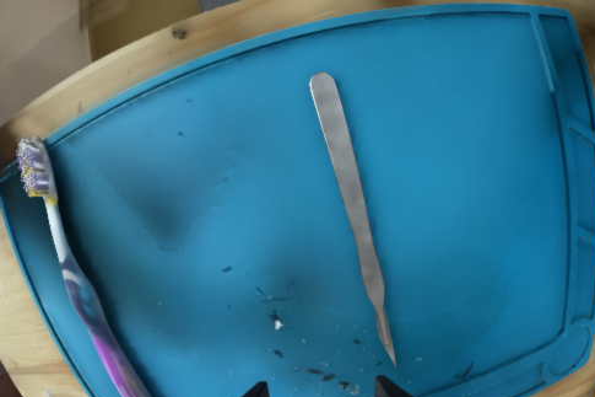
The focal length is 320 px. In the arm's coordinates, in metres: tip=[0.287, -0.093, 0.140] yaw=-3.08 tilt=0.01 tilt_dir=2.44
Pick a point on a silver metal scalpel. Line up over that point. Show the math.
Silver metal scalpel: pixel (336, 154)
Going straight down, the gripper lands at: (318, 326)
Offset right in the image ≈ 0.011 m
Offset up in the image ≈ 0.079 m
Image right, in the arm's axes = (cos(yaw), sin(yaw)) = (cos(-3.08), sin(-3.08)) = (-0.998, -0.062)
Image up, in the arm's axes = (-sin(yaw), cos(yaw)) = (0.062, -0.998)
Move = offset right × image right + offset up × image up = 0.011 × (-0.998, -0.062) + 0.079 × (0.062, -0.998) = (-0.006, -0.080) m
Target = tip + move = (0.287, -0.093) + (-0.006, -0.080) = (0.281, -0.173) m
Distance to move = √((-0.006)² + (-0.080)²) = 0.080 m
Lined up to begin with (within 0.02 m)? 0.080 ≥ 0.02, so no
